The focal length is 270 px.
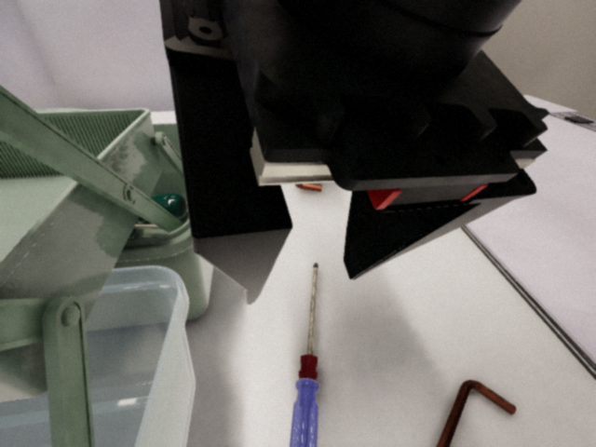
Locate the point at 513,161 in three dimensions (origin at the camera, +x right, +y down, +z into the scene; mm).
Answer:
(52, -15, 66)

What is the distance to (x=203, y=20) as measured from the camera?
78mm

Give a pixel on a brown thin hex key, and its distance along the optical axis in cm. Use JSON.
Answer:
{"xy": [453, 415], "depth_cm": 18.5}

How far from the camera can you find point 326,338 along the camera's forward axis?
233 millimetres

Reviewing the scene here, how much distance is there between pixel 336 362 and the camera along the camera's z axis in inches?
8.55

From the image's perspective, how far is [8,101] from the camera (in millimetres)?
74

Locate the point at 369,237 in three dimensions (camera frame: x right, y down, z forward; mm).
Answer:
(33, 7, 127)

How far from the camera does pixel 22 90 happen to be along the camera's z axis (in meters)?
0.600

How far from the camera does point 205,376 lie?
208 mm

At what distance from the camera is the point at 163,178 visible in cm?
35.3

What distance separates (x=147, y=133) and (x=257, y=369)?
0.620 ft

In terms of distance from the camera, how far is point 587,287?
266 mm

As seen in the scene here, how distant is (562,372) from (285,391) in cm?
21.6

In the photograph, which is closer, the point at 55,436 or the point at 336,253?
the point at 55,436

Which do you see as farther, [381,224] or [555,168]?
[555,168]

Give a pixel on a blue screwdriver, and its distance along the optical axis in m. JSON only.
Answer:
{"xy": [306, 435], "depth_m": 0.166}

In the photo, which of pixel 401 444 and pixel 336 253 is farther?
pixel 336 253

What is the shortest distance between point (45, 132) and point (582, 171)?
0.668 metres

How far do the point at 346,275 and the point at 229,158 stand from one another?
244 millimetres
